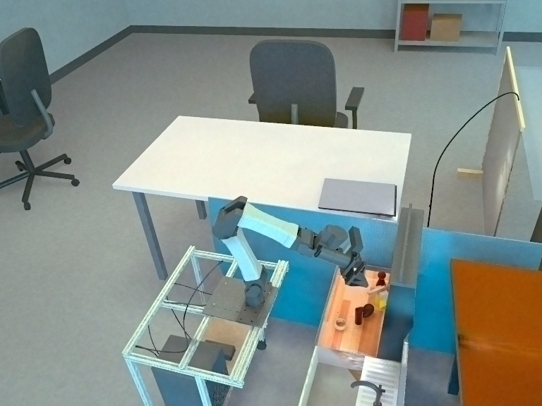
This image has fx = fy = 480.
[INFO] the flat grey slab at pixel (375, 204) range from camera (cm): 194
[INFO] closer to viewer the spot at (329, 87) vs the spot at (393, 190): spot at (393, 190)
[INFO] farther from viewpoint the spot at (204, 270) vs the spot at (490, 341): spot at (204, 270)
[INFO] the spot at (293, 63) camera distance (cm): 248
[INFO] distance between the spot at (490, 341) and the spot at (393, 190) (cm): 77
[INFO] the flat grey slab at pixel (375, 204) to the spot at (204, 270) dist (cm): 119
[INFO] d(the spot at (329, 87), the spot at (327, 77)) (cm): 6
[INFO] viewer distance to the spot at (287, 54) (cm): 245
